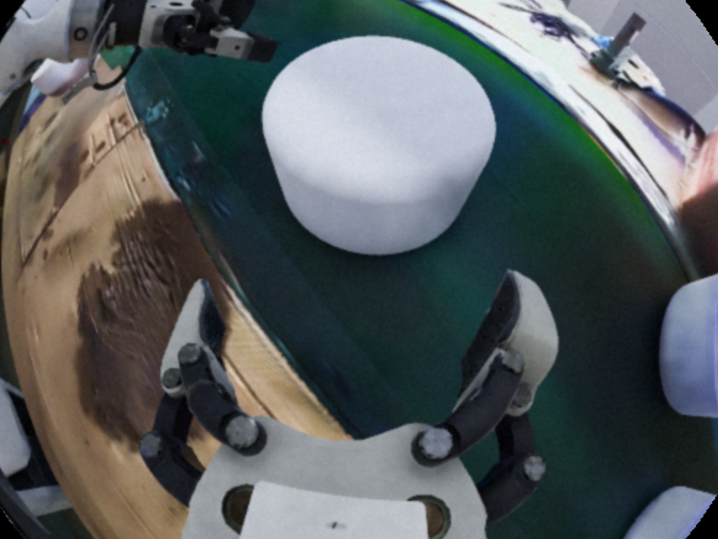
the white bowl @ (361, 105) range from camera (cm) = 14.9
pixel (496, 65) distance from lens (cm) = 28.3
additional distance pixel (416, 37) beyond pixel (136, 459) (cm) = 13.1
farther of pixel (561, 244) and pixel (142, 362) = pixel (561, 244)
